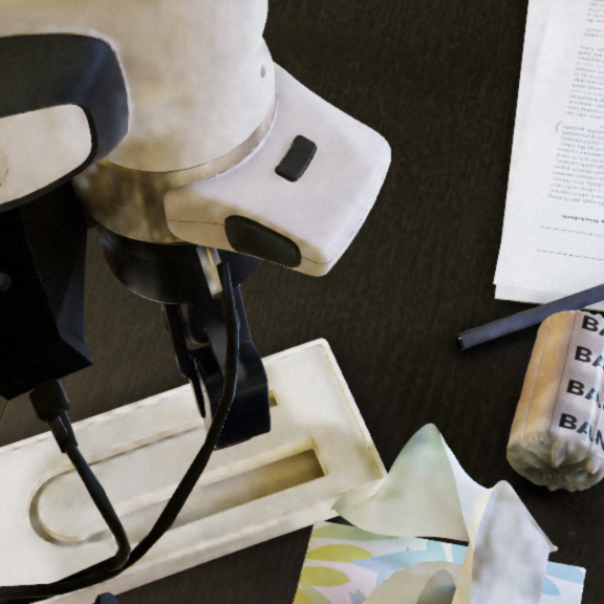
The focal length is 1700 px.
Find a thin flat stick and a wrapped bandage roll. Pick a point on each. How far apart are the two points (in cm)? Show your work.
Thin flat stick: at (578, 302), depth ≈ 88.9 cm
Wrapped bandage roll: at (558, 417), depth ≈ 80.9 cm
Gap across the image ≈ 6.1 cm
Depth gap = 88.9 - 80.9 = 8.0 cm
Total distance = √(gap across the image² + depth gap²) = √(6.1² + 8.0²) = 10.1 cm
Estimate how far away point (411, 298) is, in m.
0.918
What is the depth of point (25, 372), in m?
0.665
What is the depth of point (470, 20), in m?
1.026
